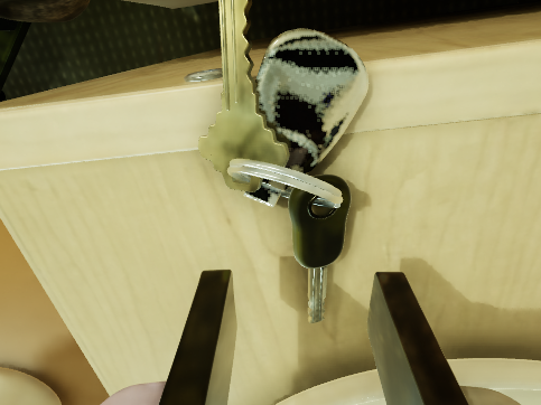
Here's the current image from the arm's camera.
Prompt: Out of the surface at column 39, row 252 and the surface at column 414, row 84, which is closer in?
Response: The surface at column 414, row 84.

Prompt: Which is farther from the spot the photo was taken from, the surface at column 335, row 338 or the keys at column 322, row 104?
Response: The surface at column 335, row 338.

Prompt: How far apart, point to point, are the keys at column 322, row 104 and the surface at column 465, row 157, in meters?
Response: 0.045 m.

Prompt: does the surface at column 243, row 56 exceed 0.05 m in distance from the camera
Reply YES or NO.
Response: YES.

